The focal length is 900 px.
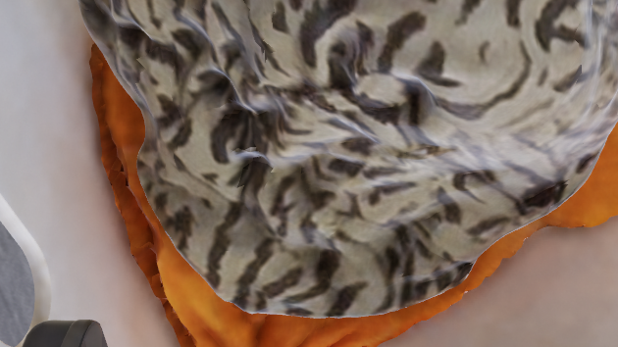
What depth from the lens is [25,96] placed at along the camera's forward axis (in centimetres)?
25.5

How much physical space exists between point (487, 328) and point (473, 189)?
75 mm

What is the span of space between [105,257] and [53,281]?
0.030 m

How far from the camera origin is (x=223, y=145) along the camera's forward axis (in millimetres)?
238

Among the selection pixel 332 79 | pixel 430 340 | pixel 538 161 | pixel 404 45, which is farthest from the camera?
pixel 430 340

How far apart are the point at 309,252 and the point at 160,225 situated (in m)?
0.049

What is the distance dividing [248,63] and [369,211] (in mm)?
64

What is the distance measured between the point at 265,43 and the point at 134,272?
131 millimetres

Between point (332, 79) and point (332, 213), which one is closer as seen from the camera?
point (332, 79)

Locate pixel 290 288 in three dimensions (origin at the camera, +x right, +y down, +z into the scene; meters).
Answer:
(-0.005, 0.034, 0.267)

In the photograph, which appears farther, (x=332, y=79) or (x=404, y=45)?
(x=332, y=79)

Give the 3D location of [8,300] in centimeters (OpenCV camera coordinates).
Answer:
(-45.5, 19.3, 141.6)

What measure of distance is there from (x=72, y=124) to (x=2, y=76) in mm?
33

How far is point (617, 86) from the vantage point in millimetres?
223

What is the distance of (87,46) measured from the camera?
0.293 metres

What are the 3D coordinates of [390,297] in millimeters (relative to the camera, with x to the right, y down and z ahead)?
(26, 39, 285)

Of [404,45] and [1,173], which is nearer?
[404,45]

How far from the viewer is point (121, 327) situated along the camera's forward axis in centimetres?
28.3

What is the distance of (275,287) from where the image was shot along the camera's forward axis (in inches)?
10.49

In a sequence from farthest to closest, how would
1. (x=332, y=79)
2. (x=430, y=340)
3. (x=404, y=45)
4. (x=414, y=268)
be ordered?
(x=430, y=340)
(x=414, y=268)
(x=332, y=79)
(x=404, y=45)

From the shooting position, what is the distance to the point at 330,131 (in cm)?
21.6

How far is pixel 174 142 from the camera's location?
245mm

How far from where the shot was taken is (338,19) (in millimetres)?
169
